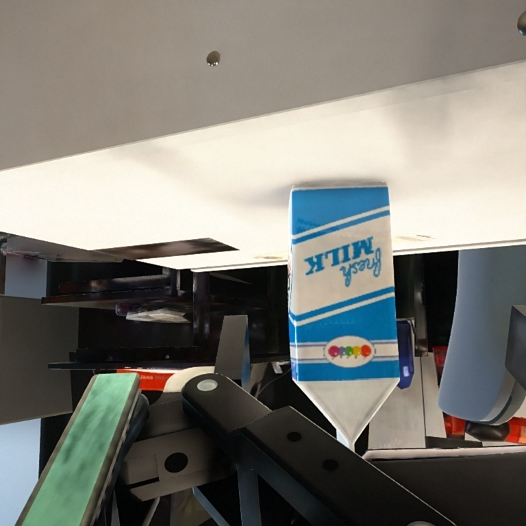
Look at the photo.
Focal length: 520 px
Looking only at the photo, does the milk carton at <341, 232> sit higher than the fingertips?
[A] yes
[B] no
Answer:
[A] yes
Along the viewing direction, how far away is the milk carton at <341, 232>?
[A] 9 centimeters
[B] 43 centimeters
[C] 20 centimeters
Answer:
[C] 20 centimeters
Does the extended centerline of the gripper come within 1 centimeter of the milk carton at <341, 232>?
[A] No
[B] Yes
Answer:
[A] No
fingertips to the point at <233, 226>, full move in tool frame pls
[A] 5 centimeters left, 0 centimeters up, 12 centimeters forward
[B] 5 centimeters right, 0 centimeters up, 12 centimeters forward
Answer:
[A] 5 centimeters left, 0 centimeters up, 12 centimeters forward
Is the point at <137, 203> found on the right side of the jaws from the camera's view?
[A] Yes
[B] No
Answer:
[B] No
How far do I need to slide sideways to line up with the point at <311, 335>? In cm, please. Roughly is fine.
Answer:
2 centimeters left
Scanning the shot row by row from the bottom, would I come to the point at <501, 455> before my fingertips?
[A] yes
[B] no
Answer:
[A] yes
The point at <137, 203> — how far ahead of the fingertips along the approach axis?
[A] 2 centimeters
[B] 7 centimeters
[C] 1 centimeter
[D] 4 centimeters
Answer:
[B] 7 centimeters
